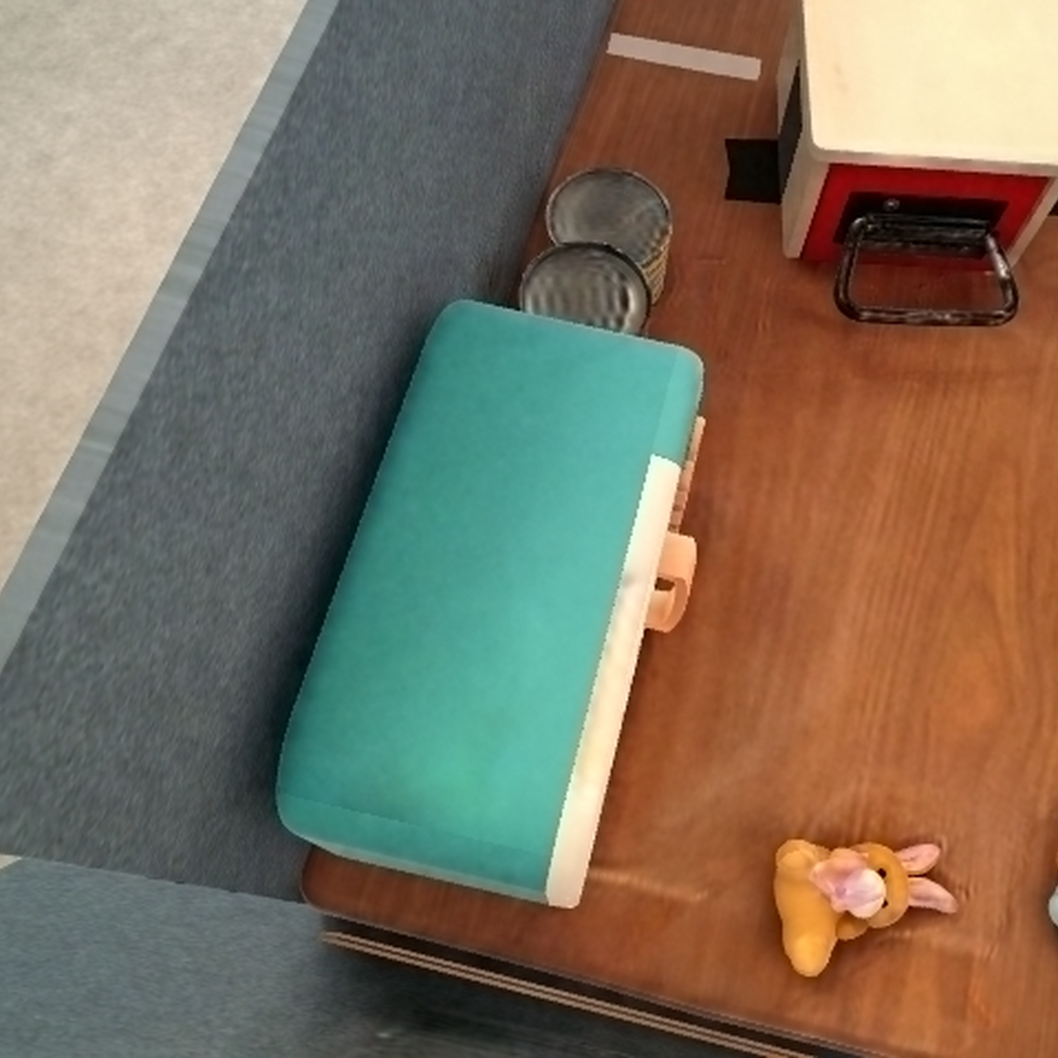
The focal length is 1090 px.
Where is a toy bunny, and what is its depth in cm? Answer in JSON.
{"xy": [829, 880], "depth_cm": 46.8}
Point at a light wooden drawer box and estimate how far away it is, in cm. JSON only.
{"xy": [895, 98], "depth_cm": 54.1}
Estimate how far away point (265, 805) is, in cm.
41.5
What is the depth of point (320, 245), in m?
0.33
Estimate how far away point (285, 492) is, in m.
0.35
